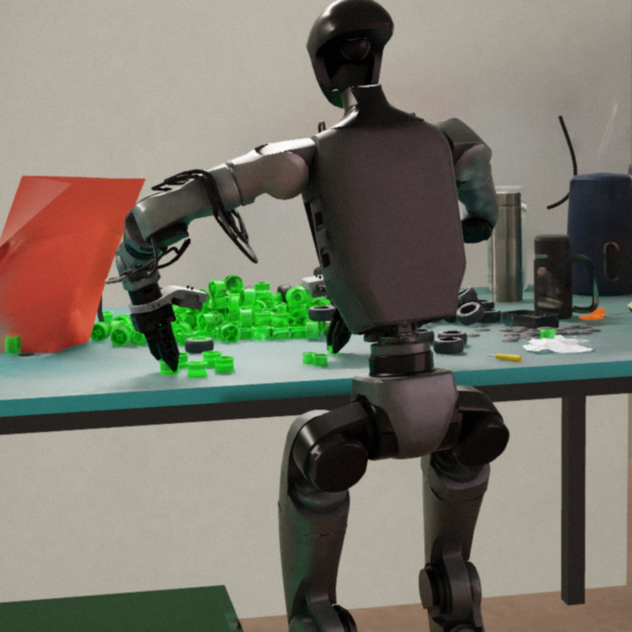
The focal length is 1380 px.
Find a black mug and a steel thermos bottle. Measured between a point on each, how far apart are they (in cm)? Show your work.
Black mug: at (557, 283), depth ≈ 254.7 cm
Steel thermos bottle: at (509, 268), depth ≈ 278.5 cm
Gap in the image plane ≈ 5.4 cm
Depth gap = 278.5 − 254.7 = 23.8 cm
Total distance = √(gap in the image plane² + depth gap²) = √(5.4² + 23.8²) = 24.4 cm
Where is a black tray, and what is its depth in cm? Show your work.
Pixel: (509, 318)
Edge pixels: (501, 315), (558, 322)
Size in the image = √((558 − 501)² + (322 − 315)²) = 57 px
True size ≈ 11.0 cm
Depth = focal length × true size ÷ size in the image = 1380 × 11.0 ÷ 57 = 266.3 cm
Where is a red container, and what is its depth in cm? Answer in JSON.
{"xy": [62, 281], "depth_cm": 238.8}
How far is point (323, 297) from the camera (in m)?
2.57
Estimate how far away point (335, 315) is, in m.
2.30
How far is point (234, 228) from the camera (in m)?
1.88
